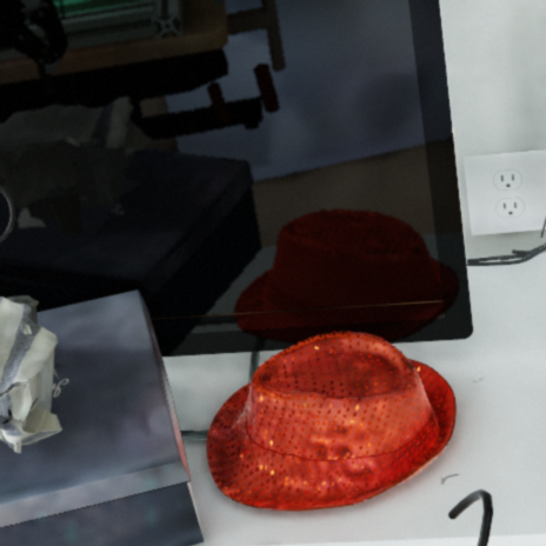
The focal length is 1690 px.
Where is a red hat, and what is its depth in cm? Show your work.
Location: (265, 441)
Edge pixels: (213, 479), (436, 371)
Apparent size = √((436 − 213)² + (479 − 371)²) = 248 px
Physical size ≈ 26.1 cm
Depth = focal length × physical size / apparent size = 1690 × 26.1 / 248 = 177.9 cm
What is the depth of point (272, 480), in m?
1.705
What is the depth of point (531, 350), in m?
1.844
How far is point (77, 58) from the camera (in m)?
1.649
